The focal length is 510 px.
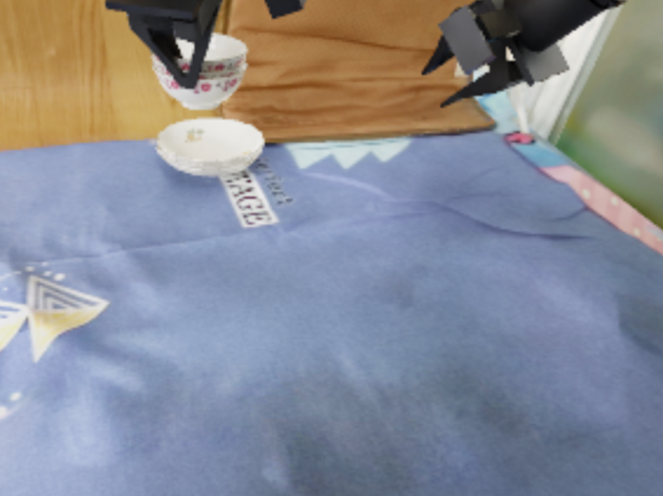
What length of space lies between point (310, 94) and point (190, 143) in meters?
0.198

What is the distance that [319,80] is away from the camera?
689mm

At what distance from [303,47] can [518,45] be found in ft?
0.939

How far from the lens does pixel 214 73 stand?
452 mm

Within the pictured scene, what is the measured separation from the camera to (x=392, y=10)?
26.85 inches

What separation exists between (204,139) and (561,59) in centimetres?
35.2

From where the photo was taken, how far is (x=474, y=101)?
31.02 inches

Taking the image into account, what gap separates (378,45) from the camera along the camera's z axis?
0.703m

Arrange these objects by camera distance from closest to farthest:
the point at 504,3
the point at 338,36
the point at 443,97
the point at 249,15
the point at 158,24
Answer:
the point at 158,24 → the point at 504,3 → the point at 249,15 → the point at 338,36 → the point at 443,97

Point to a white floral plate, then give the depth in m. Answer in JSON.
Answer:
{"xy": [233, 141], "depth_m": 0.574}

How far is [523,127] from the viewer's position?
72.2cm

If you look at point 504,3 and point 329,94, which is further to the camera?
point 329,94

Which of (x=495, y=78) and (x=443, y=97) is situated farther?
(x=443, y=97)

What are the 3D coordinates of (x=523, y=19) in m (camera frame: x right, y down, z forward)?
(0.147, -0.188, 0.451)

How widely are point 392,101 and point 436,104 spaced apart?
66mm

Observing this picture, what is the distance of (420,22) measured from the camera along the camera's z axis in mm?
711

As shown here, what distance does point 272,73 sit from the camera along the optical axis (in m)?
0.658

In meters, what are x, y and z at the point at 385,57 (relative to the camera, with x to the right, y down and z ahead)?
(0.063, -0.264, 0.717)

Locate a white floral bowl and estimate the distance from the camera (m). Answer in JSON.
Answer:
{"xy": [214, 94], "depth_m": 0.470}
